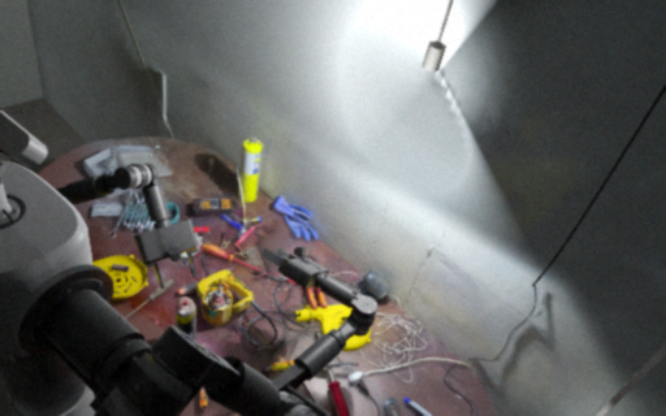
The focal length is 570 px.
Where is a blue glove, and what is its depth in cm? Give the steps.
Position in the image: (298, 226)
Edge pixels: (276, 197), (317, 239)
Size in the image = √((317 - 276)² + (239 - 197)²) = 59 px
Physical size ≈ 21.4 cm
Distance = focal length · physical size / size in the image = 570 · 21.4 / 59 = 206.7 cm
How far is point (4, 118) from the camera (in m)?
0.883
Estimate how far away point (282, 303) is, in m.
1.744
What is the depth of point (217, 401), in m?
0.985
